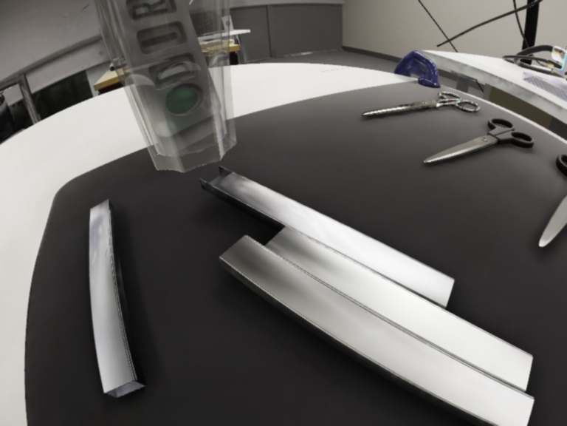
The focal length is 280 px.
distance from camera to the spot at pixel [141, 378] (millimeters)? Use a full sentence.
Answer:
From where the picture was taken, the spot at pixel [141, 378] is about 66 mm away.
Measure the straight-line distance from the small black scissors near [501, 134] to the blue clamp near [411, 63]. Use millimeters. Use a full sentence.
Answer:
The real-world distance between the small black scissors near [501, 134] and the blue clamp near [411, 63] is approximately 202 mm.
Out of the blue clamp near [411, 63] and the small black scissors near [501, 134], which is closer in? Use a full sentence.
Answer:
Looking at the blue clamp near [411, 63] and the small black scissors near [501, 134], what sits nearer the lens is the small black scissors.
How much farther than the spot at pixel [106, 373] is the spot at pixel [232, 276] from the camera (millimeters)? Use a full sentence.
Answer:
In this image, the spot at pixel [232, 276] is behind the spot at pixel [106, 373] by roughly 34 mm.
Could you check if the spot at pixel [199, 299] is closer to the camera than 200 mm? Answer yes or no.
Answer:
yes
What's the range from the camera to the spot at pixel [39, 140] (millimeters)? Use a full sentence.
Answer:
The depth at the spot at pixel [39, 140] is 294 mm.
